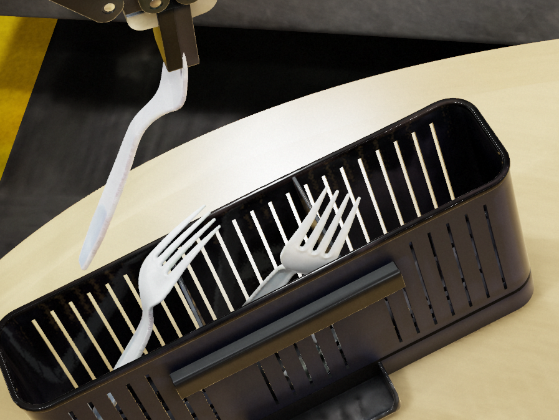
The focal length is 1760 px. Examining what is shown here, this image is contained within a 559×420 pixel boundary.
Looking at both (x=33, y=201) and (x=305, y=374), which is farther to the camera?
(x=33, y=201)

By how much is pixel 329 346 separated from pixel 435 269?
2.56 inches

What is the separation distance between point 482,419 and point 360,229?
0.115 m

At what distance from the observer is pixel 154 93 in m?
1.804

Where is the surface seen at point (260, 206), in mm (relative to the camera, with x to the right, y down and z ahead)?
(-9, -2, 870)

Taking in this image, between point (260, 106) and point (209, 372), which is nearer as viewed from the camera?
point (209, 372)

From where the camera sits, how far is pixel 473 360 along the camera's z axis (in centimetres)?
91.0

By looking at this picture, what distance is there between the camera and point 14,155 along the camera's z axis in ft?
5.917

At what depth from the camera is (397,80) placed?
40.39 inches

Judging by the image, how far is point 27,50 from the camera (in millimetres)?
1881

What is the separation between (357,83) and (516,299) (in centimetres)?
18.6

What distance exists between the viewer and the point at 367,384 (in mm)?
910

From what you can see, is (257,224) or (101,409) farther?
(257,224)

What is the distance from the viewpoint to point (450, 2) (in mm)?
1489

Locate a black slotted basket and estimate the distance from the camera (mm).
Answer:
[444,254], 858 mm

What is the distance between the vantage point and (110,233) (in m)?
1.012

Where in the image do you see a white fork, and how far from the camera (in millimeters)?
(172, 101), 734 millimeters

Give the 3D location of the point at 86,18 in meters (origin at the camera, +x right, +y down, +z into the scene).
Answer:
(-0.181, -0.179, 1.654)

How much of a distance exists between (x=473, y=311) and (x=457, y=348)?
2.4 centimetres
